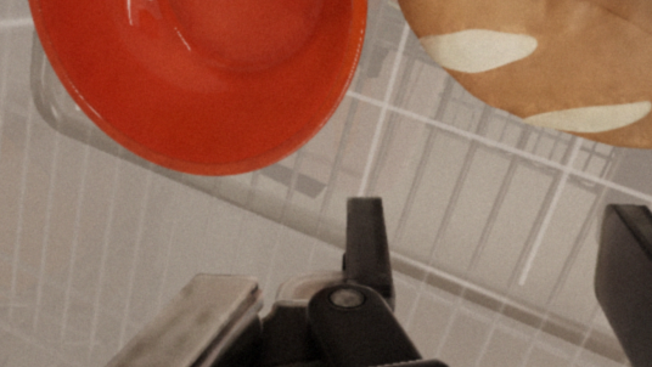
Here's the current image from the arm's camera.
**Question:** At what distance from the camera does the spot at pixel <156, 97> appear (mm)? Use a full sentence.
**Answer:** The estimated depth of the spot at pixel <156, 97> from the camera is 389 millimetres.

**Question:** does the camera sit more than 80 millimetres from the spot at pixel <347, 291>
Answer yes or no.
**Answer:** Yes.

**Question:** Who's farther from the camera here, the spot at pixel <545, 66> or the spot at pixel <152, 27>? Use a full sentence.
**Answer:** In terms of distance to the camera, between the spot at pixel <545, 66> and the spot at pixel <152, 27> the larger belongs to the spot at pixel <152, 27>.

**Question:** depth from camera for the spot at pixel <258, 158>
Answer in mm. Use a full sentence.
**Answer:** The distance from the camera to the spot at pixel <258, 158> is 349 millimetres.

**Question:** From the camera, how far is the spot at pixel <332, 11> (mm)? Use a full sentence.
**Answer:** The spot at pixel <332, 11> appears at a camera distance of 359 millimetres.

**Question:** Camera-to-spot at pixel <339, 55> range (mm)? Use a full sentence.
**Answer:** The z-distance from the camera to the spot at pixel <339, 55> is 342 millimetres.

